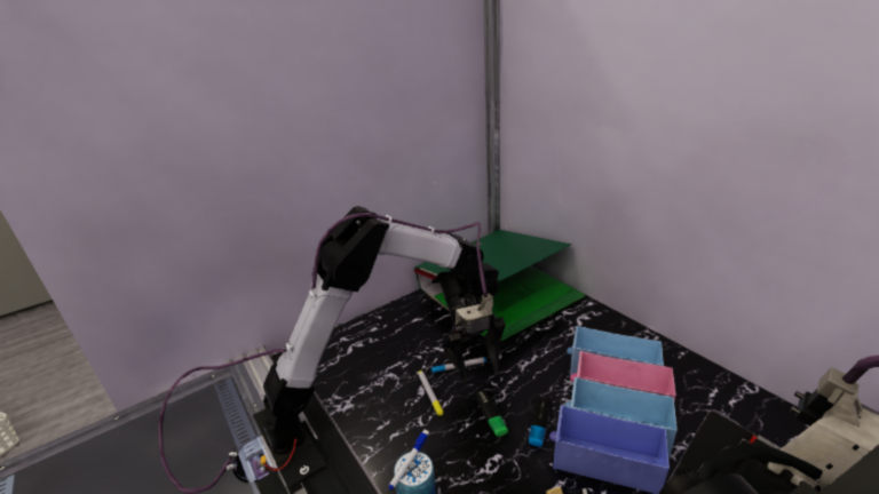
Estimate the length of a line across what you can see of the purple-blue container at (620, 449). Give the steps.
True size ≈ 10.1 cm
Opposite edges: (602, 480), (617, 418)
Apparent size = √((617 - 602)² + (480 - 418)²) = 64 px
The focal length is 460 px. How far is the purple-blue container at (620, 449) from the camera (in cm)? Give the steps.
Distance = focal length · true size / apparent size = 460 · 10.1 / 64 = 72.6 cm
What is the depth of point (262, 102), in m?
0.916
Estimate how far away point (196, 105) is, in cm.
85.2
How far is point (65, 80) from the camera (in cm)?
73.5
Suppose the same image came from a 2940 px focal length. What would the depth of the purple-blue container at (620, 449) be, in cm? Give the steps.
Distance = focal length · true size / apparent size = 2940 · 10.1 / 64 = 464.0 cm
